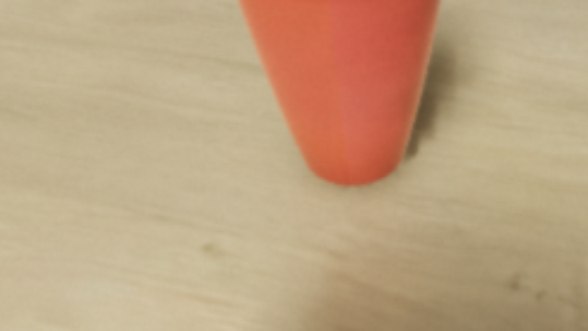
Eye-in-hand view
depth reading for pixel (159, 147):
262 mm
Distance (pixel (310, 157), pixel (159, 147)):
85 mm
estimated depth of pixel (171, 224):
227 mm
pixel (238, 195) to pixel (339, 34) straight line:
104 mm
